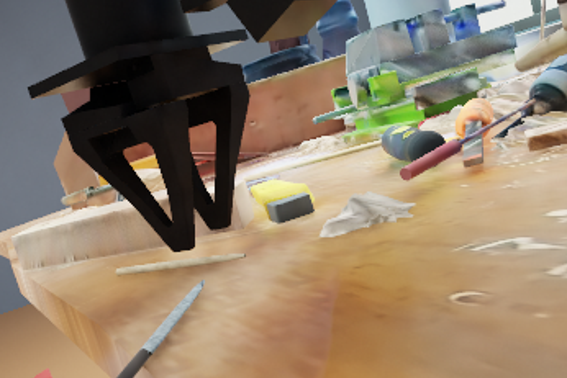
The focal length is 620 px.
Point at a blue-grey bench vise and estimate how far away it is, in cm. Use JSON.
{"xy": [418, 79], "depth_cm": 70.8}
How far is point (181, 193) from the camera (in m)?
0.301
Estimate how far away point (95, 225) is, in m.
0.466
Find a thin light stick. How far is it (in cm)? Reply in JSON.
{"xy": [164, 267], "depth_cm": 35.1}
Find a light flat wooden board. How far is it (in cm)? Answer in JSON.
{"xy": [115, 226], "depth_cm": 45.4}
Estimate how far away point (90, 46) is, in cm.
29.9
